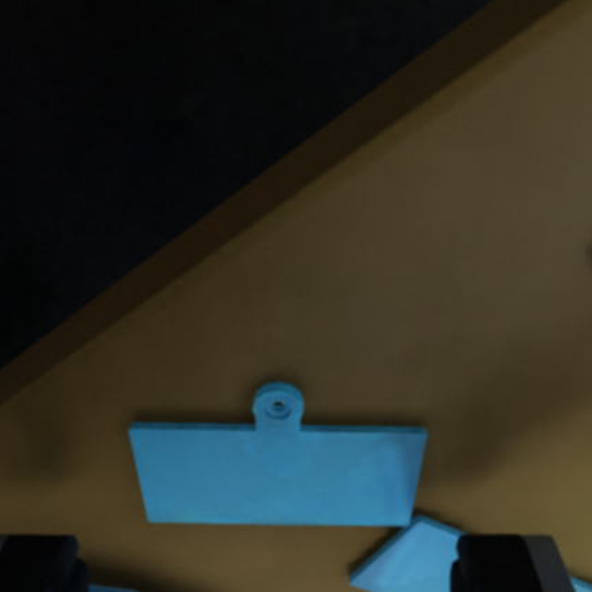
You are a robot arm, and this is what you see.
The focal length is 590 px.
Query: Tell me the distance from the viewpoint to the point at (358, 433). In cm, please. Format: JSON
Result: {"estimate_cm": 10}
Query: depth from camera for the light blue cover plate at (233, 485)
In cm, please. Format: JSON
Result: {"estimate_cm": 11}
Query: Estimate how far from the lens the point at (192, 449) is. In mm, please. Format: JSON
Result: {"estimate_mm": 105}
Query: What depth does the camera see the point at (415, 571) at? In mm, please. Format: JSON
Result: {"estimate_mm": 123}
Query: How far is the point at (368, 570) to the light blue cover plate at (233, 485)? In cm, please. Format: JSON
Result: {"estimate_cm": 4}
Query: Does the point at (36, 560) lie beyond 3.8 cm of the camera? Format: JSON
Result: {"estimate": true}
